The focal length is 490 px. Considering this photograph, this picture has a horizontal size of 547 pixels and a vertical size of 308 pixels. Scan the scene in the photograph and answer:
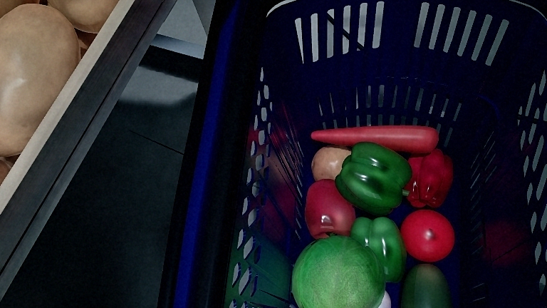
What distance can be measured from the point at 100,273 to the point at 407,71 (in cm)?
51.5

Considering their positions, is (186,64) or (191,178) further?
(186,64)

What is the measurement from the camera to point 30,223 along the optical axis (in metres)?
0.286

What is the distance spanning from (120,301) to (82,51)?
1.538 ft

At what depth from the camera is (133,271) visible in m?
0.723

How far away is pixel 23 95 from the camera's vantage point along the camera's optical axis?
0.253 m

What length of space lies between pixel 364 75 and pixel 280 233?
0.690ft

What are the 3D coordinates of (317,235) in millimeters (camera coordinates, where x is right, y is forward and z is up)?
(57, 639, -105)

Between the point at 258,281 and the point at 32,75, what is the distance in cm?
27.7

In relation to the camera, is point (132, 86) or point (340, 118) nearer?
point (340, 118)

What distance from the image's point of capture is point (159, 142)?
31.81 inches

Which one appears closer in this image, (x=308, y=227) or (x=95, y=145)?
(x=308, y=227)

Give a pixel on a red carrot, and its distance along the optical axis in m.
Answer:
[407, 143], 0.627 m

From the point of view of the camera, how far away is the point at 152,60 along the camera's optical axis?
0.880m

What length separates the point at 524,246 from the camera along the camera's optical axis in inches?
17.77

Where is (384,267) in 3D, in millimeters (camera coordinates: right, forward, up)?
(133, 596, -136)

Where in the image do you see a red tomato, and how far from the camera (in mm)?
(427,232), 616 mm

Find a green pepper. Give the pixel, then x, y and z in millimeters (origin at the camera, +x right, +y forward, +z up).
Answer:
(374, 162), at (123, 606, -11)

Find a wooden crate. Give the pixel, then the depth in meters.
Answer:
[129, 26], 0.289 meters

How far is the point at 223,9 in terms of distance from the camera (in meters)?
0.442

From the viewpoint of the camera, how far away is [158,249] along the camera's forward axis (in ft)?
2.403
